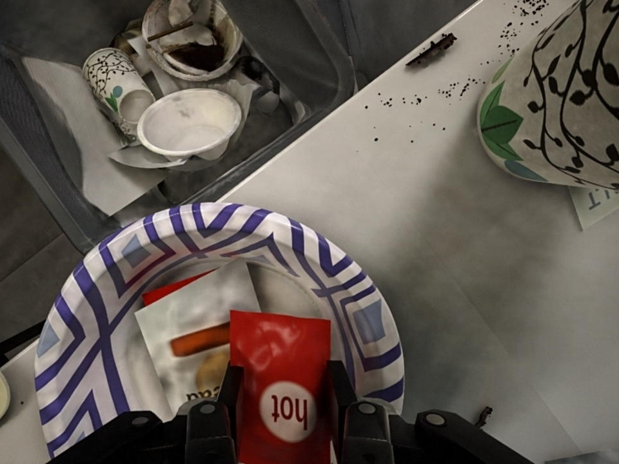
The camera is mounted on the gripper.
**Is it the case that the paper cup seen at (x=115, y=83) is closer to the camera than the point at (x=190, y=186)?**
yes

**Is the point at (x=268, y=259) nearer the camera than the paper bowl seen at (x=169, y=122) is?**
yes

**How far does the camera sit from the point at (x=255, y=401) in inches? Digits only.**
6.3

